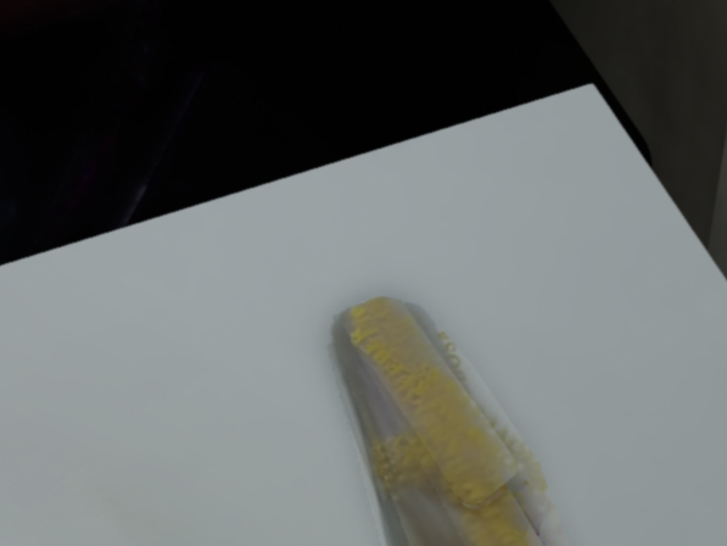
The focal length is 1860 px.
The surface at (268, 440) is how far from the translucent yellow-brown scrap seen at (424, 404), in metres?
0.05
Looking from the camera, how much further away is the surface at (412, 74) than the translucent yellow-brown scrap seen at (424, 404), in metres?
0.73
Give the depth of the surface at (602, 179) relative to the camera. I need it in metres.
0.67
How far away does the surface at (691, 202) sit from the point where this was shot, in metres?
1.49
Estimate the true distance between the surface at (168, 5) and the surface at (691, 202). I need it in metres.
0.44
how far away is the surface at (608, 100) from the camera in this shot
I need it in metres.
1.29
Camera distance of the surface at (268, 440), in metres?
0.60
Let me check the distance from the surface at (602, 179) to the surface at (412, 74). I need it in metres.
0.66
